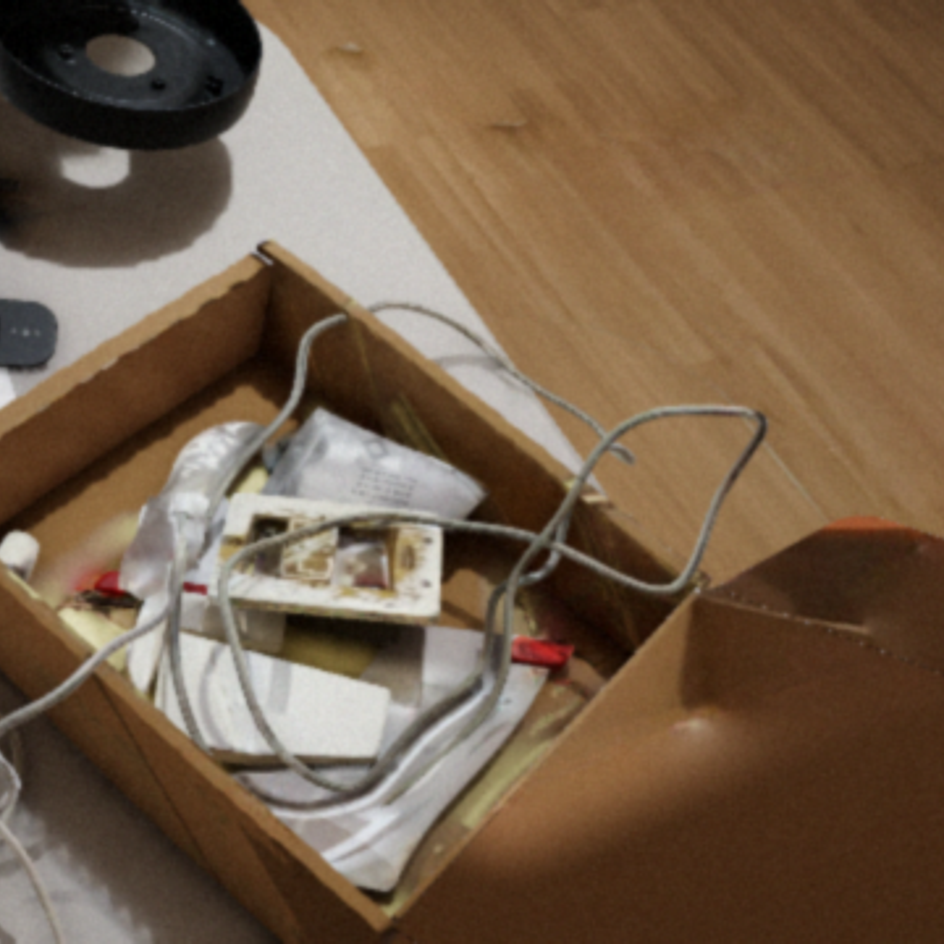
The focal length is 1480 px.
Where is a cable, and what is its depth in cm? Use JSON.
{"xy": [460, 738], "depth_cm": 64.8}
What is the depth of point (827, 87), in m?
2.365
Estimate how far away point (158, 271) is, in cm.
80.6
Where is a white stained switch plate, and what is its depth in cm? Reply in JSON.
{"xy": [331, 583], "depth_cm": 66.3}
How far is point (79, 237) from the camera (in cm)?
81.2
